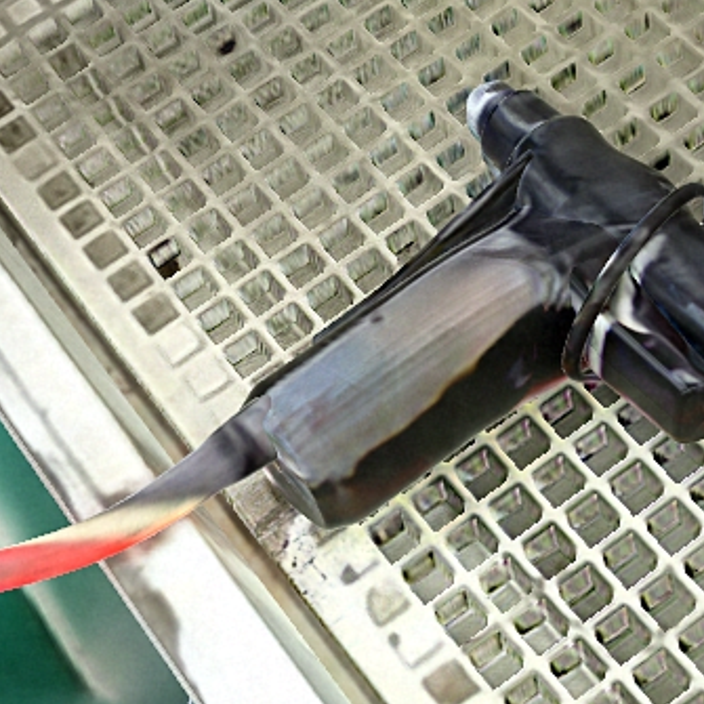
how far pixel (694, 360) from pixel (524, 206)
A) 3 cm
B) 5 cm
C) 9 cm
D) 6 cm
D) 6 cm
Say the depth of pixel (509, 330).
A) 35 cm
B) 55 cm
A) 35 cm
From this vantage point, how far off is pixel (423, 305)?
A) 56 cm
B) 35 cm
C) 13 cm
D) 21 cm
B) 35 cm
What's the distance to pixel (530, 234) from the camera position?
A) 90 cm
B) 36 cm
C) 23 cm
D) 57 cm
B) 36 cm
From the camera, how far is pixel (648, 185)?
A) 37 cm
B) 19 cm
A) 37 cm
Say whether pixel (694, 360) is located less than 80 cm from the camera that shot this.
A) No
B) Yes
B) Yes
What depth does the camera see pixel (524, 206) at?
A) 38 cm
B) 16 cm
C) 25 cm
A) 38 cm
